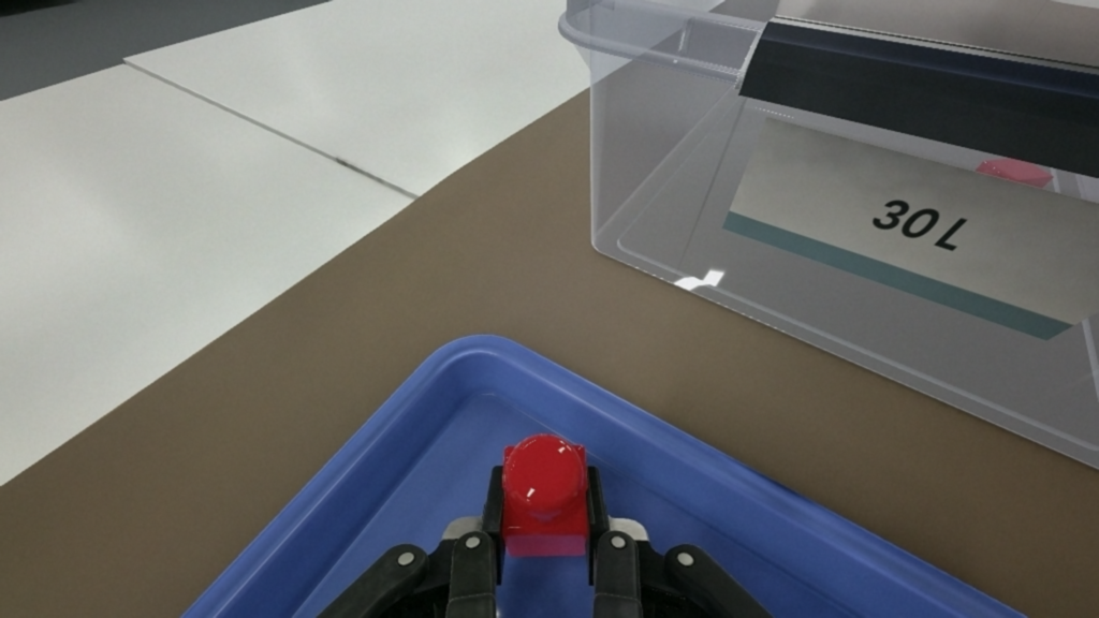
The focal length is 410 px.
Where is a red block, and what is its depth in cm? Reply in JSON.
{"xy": [535, 464], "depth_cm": 13.7}
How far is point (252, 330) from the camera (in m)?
0.287
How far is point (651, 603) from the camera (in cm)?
11.5
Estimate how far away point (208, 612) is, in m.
0.161
